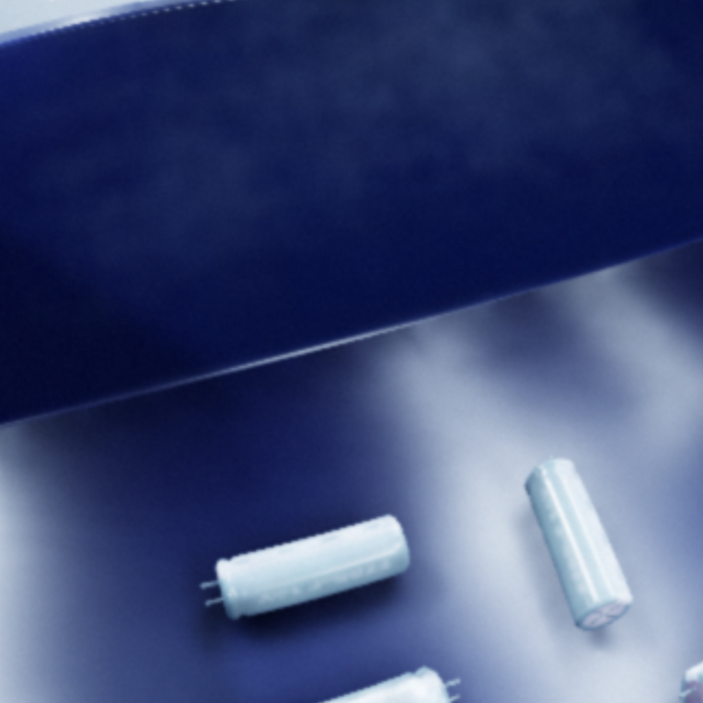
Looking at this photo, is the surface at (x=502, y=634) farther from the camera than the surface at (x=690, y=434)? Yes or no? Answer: no
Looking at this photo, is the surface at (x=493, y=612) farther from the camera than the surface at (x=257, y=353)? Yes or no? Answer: no
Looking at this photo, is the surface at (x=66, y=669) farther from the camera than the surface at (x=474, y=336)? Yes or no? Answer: no
